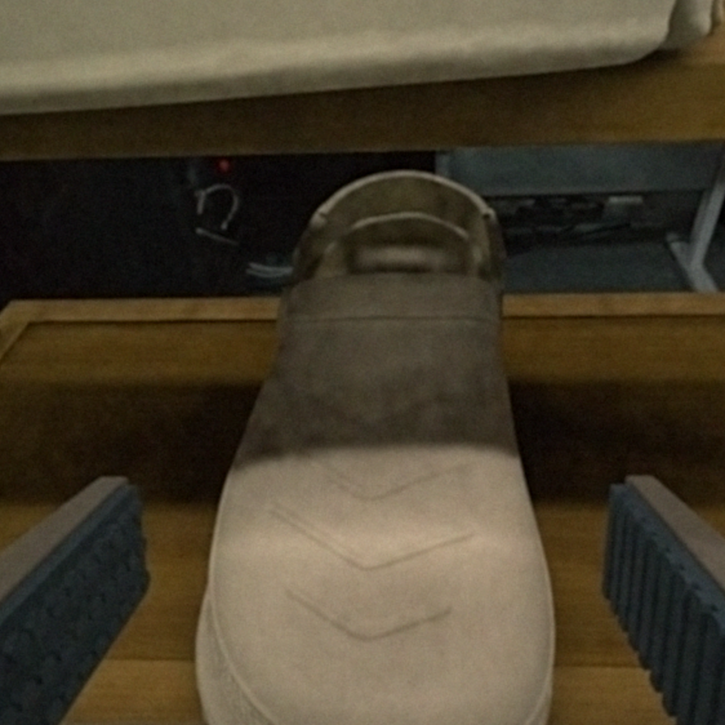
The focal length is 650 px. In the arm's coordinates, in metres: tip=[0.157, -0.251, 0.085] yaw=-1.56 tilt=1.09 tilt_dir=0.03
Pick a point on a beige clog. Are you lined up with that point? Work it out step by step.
Beige clog: pixel (409, 444)
Spot straight below the gripper: (391, 633)
Gap right in the picture ≈ 0.005 m
Gap up in the picture ≈ 0.053 m
Picture right, in the arm's axes = (cos(yaw), sin(yaw)) = (cos(-1.56), sin(-1.56)) = (0.011, -1.000)
Picture up, in the arm's axes = (-sin(yaw), cos(yaw)) = (1.000, 0.011)
Move = gap right × picture right + gap up × picture up = 0.005 × (0.011, -1.000) + 0.053 × (1.000, 0.011) = (0.053, -0.004) m
New position = tip + move = (0.157, -0.251) + (0.053, -0.004) = (0.210, -0.255) m
Distance to move = √(0.053² + (-0.004)²) = 0.053 m
Lined up (within 0.02 m)? 0.053 ≥ 0.02, so no
